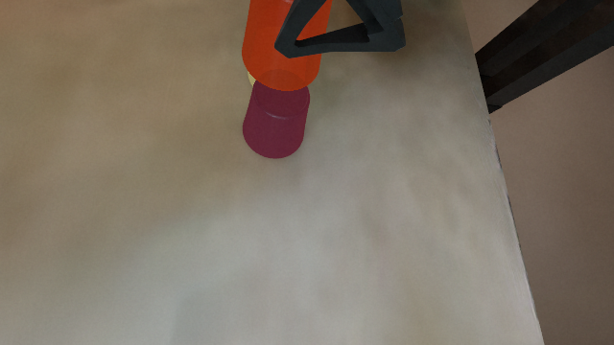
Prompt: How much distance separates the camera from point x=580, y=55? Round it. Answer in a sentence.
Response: In this image, the depth of point x=580, y=55 is roughly 19 inches.

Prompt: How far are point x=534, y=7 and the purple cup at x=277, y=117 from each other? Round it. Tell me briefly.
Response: Point x=534, y=7 and the purple cup at x=277, y=117 are 26 inches apart.

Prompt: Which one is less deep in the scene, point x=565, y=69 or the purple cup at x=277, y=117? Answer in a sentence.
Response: Between point x=565, y=69 and the purple cup at x=277, y=117, the lens is nearest to the purple cup at x=277, y=117.

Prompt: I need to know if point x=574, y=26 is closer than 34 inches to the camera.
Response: yes

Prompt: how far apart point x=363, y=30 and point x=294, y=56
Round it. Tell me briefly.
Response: The Euclidean distance from point x=363, y=30 to point x=294, y=56 measures 2 inches.

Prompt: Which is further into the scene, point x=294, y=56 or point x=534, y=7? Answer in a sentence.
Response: Checking point x=294, y=56 against point x=534, y=7, the farther from the camera turns out to be point x=534, y=7.

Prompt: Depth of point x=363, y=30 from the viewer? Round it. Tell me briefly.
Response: Along the camera's viewing axis, point x=363, y=30 is 6 inches out.

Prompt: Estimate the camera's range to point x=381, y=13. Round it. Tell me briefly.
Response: The depth of point x=381, y=13 is 5 inches.

